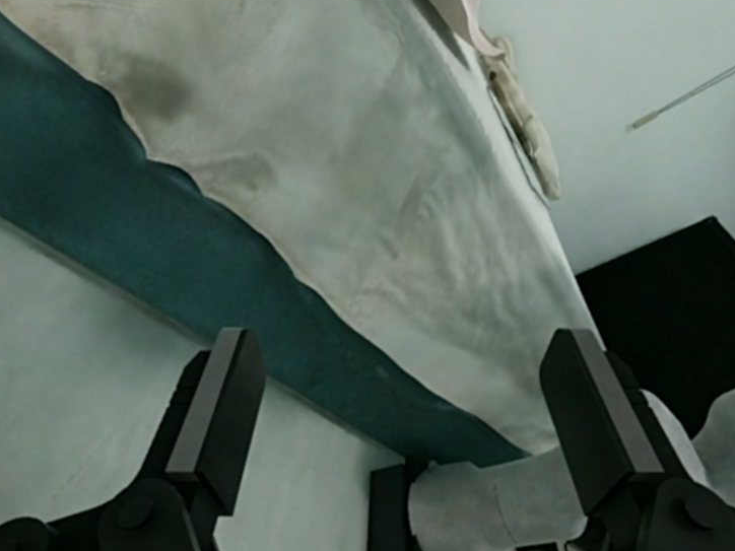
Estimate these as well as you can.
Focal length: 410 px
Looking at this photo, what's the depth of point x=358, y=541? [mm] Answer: Point x=358, y=541 sits about 616 millimetres away.
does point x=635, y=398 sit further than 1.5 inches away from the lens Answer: Yes
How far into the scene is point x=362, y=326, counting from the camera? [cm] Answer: The camera is 49.8 centimetres from point x=362, y=326.
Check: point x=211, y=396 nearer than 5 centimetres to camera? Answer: No
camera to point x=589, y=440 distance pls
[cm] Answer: Somewhere near 8.2 centimetres.
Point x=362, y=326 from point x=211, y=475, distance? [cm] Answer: About 42.4 centimetres, straight-line.
